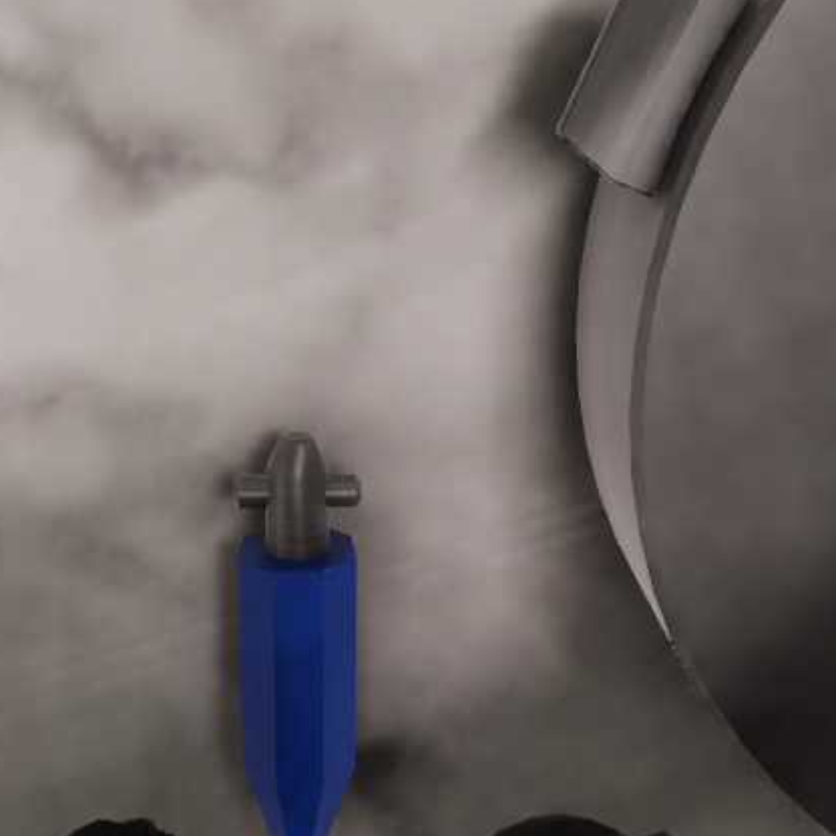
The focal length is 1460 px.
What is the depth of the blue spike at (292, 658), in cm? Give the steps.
True size ~ 1.3 cm
Edges: (241, 658), (355, 658)
Apparent size = 355 - 241 = 114 px
Depth = focal length * true size / apparent size = 1460 * 1.3 / 114 = 16.6 cm
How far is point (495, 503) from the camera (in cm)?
16.9
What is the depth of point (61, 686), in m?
0.178
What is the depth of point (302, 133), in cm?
15.4
